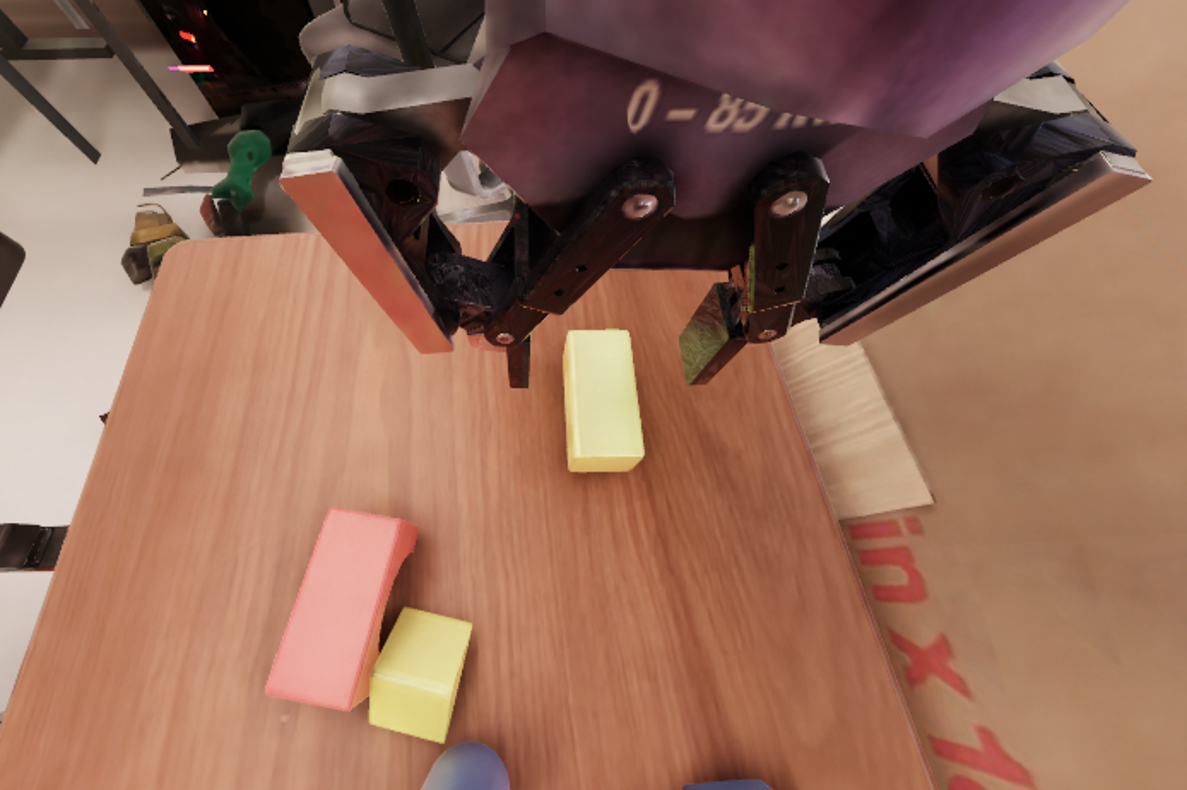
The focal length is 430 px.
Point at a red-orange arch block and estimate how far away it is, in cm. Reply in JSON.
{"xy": [353, 568], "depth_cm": 15.4}
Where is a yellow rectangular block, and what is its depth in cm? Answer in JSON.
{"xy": [620, 448], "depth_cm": 17.4}
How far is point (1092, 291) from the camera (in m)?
0.134
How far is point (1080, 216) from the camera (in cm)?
7.6
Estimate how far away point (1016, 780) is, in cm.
14.7
